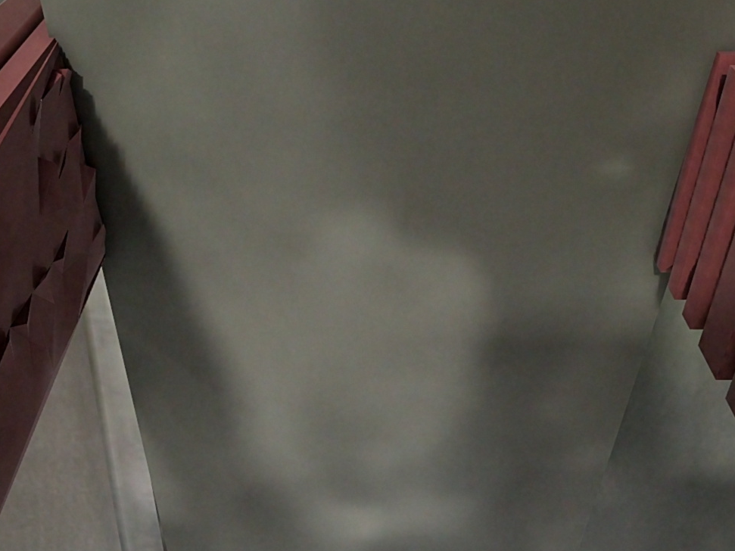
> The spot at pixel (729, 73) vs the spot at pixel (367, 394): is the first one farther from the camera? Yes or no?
No
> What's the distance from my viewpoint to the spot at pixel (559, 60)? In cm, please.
About 6.5cm
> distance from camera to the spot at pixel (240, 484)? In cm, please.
About 9.9cm
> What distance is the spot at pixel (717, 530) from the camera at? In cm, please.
About 19.4cm
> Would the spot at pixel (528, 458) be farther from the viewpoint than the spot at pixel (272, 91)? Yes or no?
Yes
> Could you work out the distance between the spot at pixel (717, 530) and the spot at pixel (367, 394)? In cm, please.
About 13.9cm
